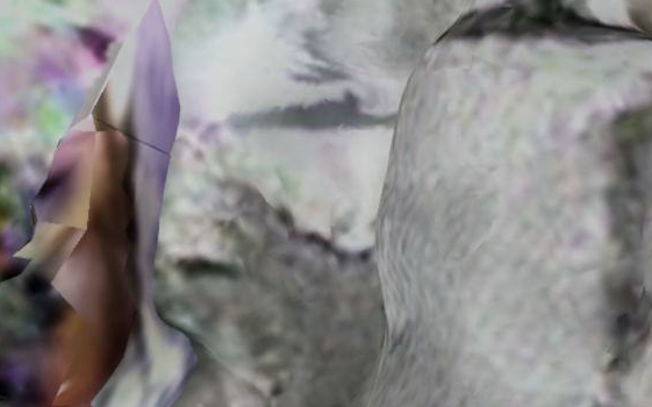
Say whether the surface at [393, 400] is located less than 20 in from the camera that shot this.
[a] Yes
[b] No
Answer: a
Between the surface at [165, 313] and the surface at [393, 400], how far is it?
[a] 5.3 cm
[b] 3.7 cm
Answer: b
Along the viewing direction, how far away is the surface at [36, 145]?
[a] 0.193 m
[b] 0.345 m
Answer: a
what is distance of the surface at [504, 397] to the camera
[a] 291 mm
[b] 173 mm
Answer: b
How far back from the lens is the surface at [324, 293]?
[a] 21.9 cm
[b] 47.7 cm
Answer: a
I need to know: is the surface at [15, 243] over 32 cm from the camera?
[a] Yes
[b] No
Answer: b
